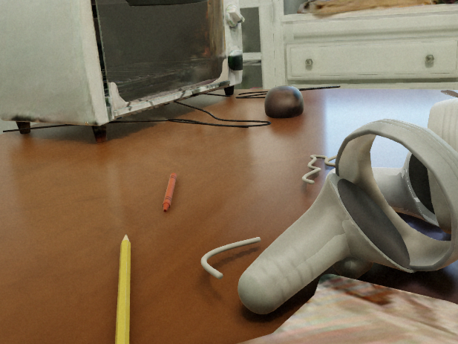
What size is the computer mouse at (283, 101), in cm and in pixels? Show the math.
Actual size: about 5.7 cm
Opposite edges: (264, 101), (303, 101)
Size in the image = 303 - 264 = 39 px
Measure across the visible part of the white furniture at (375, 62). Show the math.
Actual size: about 15.1 cm
Opposite edges: (374, 38), (376, 79)
Size in the image = sqrt((376 - 374)^2 + (79 - 38)^2) = 41 px
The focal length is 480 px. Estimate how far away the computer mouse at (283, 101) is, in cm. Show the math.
Distance from the camera = focal length * actual size / size in the image = 480 * 5.7 / 39 = 70.2 cm
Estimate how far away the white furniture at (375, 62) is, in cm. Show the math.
Distance from the camera = focal length * actual size / size in the image = 480 * 15.1 / 41 = 176.8 cm
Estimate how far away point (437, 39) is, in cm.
171.1
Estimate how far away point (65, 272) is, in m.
0.330
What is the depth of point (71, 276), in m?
0.324
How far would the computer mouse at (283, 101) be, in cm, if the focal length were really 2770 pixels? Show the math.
Distance from the camera = focal length * actual size / size in the image = 2770 * 5.7 / 39 = 404.8 cm
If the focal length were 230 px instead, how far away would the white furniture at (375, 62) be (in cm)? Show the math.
Distance from the camera = focal length * actual size / size in the image = 230 * 15.1 / 41 = 84.7 cm
